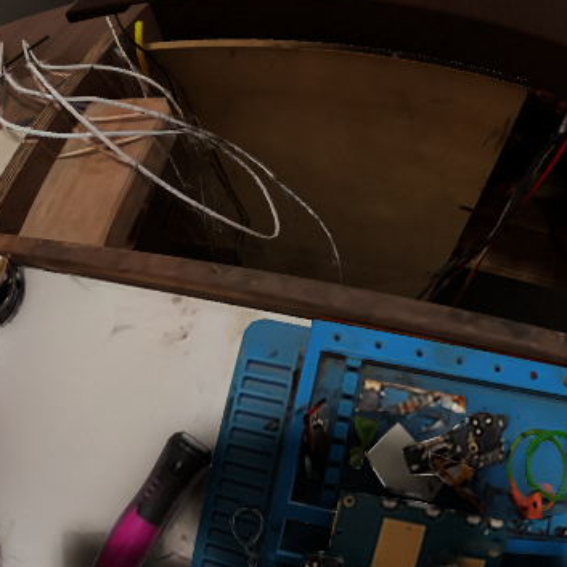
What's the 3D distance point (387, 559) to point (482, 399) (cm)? 7.1 centimeters
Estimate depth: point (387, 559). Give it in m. 0.123 meters
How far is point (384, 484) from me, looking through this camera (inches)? 5.5 inches
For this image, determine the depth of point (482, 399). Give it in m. 0.152 meters
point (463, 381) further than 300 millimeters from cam no
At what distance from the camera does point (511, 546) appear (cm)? 12.1 centimeters
